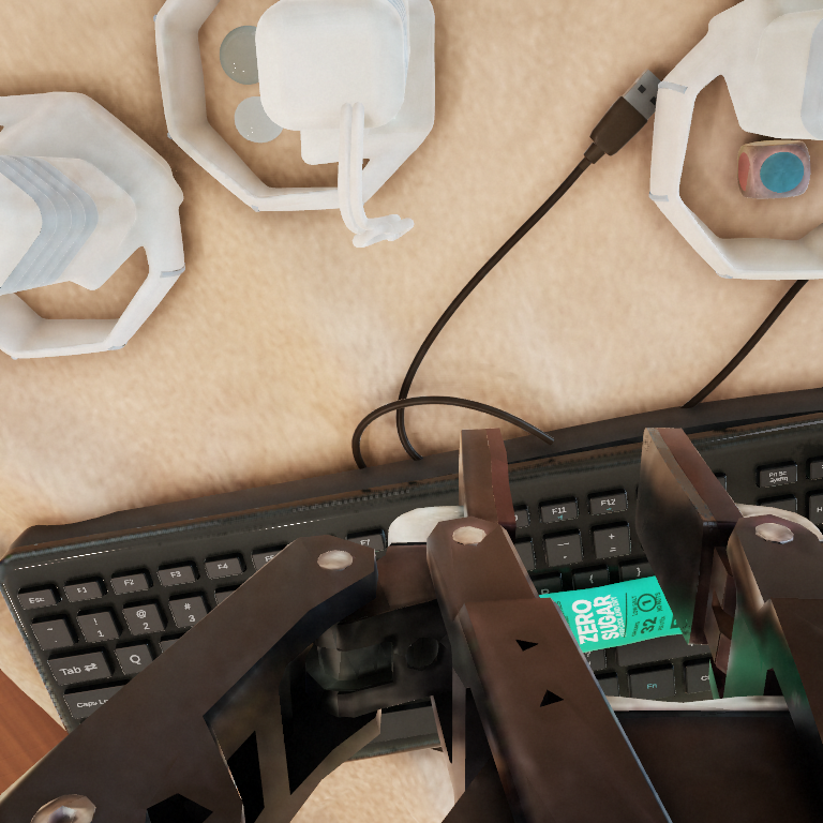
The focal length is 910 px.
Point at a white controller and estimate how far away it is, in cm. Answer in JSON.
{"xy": [105, 179], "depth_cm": 28.9}
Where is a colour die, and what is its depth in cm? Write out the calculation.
Location: (768, 168)
Edge pixels: (737, 169), (809, 169)
Size in pixels = 809 - 737 = 72 px
Real size ~ 2.5 cm
Depth = focal length * real size / size in pixels = 910 * 2.5 / 72 = 31.6 cm
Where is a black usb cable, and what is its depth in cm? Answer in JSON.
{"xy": [631, 122], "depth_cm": 31.9}
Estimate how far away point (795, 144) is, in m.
0.312
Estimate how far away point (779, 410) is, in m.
0.348
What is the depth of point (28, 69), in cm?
32.2
